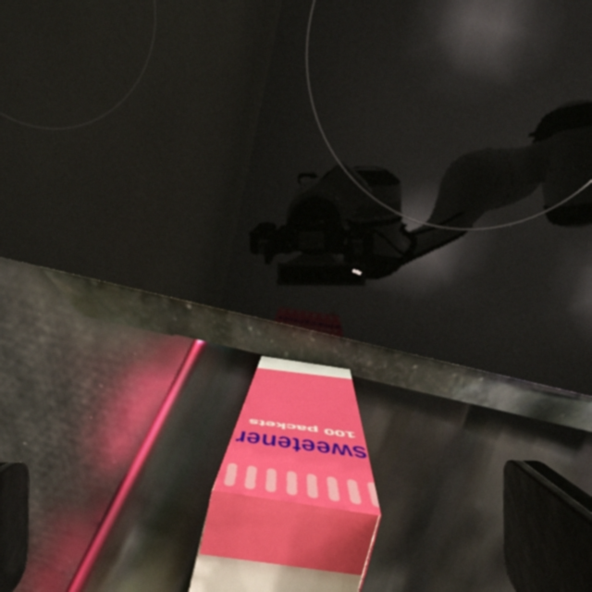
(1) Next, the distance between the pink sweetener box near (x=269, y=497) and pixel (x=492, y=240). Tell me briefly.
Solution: Around 208 mm, point to point.
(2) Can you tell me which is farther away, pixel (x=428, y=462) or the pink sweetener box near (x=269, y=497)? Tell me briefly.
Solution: Pixel (x=428, y=462) is the farther one.
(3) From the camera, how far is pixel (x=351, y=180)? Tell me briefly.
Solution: Depth: 276 mm.
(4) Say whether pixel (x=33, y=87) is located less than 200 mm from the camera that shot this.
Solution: No.
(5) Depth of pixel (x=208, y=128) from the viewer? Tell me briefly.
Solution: Close to 274 mm.
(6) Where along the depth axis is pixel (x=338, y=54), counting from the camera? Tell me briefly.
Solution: Close to 262 mm.
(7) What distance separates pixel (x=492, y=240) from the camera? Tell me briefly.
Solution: Looks like 280 mm.
